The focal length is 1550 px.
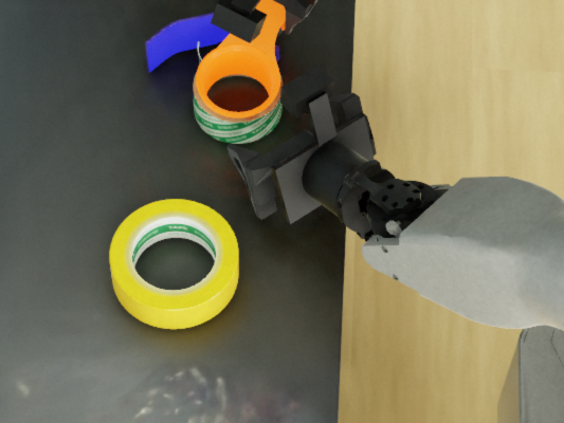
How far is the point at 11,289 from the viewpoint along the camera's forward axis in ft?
4.686

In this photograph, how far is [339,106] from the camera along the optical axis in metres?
1.449

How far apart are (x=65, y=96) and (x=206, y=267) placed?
0.243 meters

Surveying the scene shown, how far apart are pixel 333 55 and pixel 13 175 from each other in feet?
1.136

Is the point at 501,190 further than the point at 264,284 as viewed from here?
No

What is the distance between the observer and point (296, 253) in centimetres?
145.5

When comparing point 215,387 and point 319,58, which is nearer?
point 215,387

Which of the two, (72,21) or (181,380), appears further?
(72,21)

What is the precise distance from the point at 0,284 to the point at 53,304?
0.054 m

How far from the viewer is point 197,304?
1.382 meters

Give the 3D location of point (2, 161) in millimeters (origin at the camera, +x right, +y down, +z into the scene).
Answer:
(-271, -49, 1503)

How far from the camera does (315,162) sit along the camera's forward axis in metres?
1.401

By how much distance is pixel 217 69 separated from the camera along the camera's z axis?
1.530m

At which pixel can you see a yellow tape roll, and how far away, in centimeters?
(181,311), 138.1 centimeters

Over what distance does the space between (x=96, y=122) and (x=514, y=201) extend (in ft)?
1.568

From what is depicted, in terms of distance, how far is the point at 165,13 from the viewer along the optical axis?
1.603 meters

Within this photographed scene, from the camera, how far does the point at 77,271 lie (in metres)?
1.440

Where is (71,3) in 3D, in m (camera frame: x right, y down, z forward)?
(-0.219, -0.216, 1.607)
